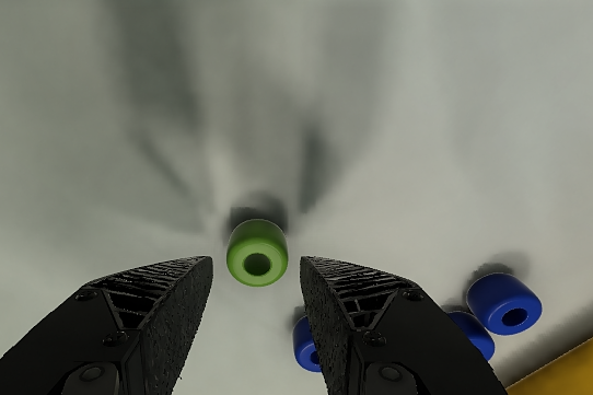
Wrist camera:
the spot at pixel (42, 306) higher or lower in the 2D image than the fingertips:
Lower.
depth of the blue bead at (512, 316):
16.4 cm.
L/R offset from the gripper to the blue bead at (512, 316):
Right: 12.8 cm.
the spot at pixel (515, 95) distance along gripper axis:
0.5 cm.
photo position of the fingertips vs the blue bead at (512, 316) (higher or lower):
Higher.
